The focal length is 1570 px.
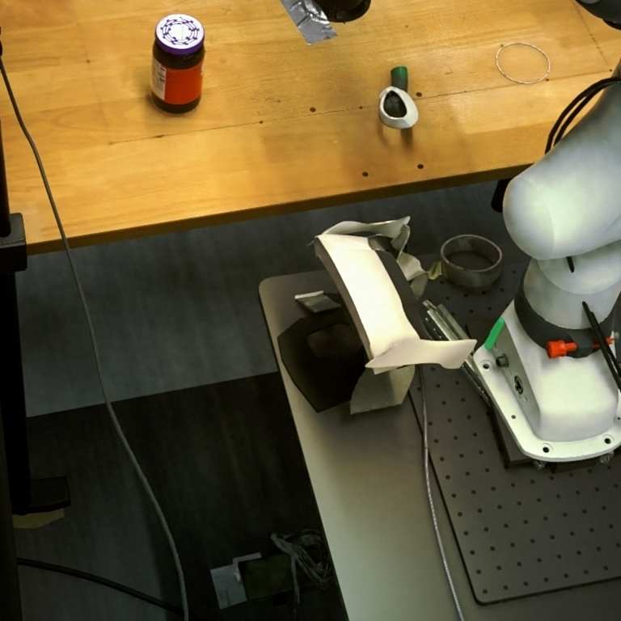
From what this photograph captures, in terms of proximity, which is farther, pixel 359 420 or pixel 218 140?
pixel 218 140

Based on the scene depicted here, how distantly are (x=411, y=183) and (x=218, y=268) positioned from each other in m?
0.996

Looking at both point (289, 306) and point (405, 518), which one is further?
point (289, 306)

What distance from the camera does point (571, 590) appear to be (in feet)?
6.093

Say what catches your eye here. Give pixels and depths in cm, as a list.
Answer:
- wide ring [483, 247]: 210.8 cm
- jar [169, 95]: 214.2 cm
- curved shell [365, 289]: 179.0 cm

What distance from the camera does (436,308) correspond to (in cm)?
204.5

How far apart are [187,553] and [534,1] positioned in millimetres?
1113

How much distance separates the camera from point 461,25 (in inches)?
92.05

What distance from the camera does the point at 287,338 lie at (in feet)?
6.582

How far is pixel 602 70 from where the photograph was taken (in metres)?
2.318

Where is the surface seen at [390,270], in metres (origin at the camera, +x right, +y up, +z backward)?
(0.094, 0.047, -1.833)

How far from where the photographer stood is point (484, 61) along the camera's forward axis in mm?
2303

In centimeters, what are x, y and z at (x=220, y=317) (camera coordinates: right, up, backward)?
(-17.4, -1.3, -303.5)

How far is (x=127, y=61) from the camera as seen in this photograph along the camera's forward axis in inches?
87.64

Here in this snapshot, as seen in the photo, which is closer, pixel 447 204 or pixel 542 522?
pixel 542 522

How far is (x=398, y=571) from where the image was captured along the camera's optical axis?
1847 mm

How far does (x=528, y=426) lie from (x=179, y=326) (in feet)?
3.992

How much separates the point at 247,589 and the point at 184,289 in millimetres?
678
